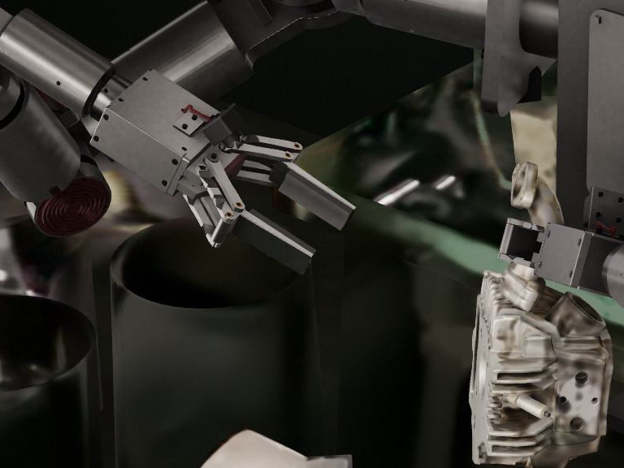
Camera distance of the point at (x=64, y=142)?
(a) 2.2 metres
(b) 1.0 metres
a
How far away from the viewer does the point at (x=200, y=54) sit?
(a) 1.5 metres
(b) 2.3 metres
b
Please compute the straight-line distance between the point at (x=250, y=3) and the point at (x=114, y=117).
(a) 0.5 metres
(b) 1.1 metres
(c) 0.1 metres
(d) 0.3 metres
d
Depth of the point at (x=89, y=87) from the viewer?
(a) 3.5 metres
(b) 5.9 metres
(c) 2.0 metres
c
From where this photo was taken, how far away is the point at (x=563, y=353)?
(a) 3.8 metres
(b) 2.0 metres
b
